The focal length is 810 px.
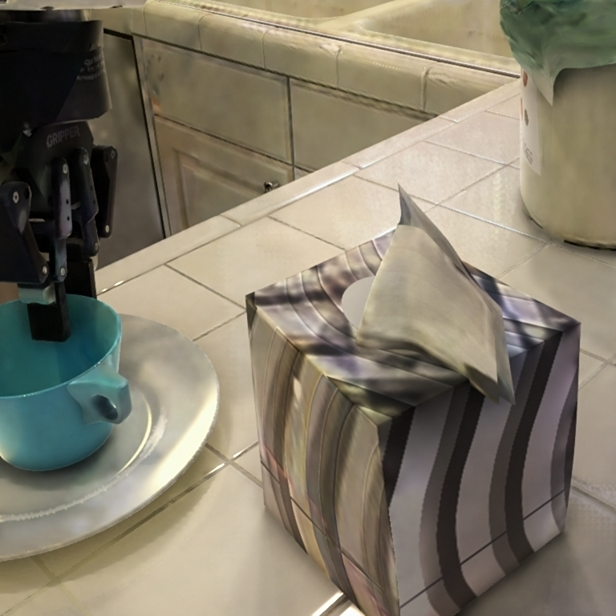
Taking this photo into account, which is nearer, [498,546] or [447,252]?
[447,252]

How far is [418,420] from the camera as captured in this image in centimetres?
29.9

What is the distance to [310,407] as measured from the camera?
0.336 metres

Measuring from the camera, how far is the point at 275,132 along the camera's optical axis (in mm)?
1349

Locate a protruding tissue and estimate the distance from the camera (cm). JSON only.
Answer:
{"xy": [427, 289], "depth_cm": 30.7}

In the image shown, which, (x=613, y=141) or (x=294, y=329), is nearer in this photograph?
(x=294, y=329)

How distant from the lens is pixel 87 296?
1.644 feet

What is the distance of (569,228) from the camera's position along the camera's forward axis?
25.21 inches

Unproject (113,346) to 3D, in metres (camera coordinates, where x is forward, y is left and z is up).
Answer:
(0.435, 0.104, -0.021)

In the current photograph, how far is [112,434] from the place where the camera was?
47.6 centimetres

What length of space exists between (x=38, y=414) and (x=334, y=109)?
0.902 m

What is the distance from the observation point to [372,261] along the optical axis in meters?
0.383

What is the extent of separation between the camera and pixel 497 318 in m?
0.289

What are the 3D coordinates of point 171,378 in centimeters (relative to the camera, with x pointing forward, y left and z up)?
(50.1, 8.4, -4.4)

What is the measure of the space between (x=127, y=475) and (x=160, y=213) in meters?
1.362

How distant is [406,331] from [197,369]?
20.9 cm

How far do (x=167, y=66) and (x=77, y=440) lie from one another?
117.9 cm

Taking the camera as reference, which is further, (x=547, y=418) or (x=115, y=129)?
(x=115, y=129)
